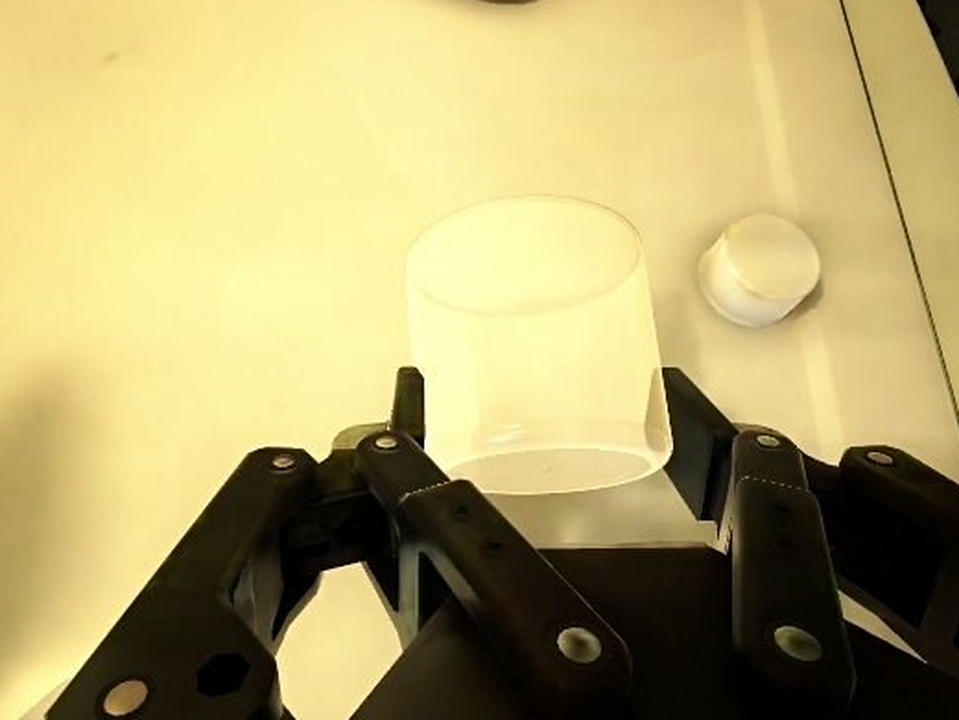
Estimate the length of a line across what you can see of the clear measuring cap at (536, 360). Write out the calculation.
Actual span ≈ 8.0 cm
Edges: (514, 196), (554, 492)
Apparent span = sqrt((554 - 514)^2 + (492 - 196)^2) = 299 px
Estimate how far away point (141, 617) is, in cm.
7.9
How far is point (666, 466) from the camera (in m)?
0.156
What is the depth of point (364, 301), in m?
0.225
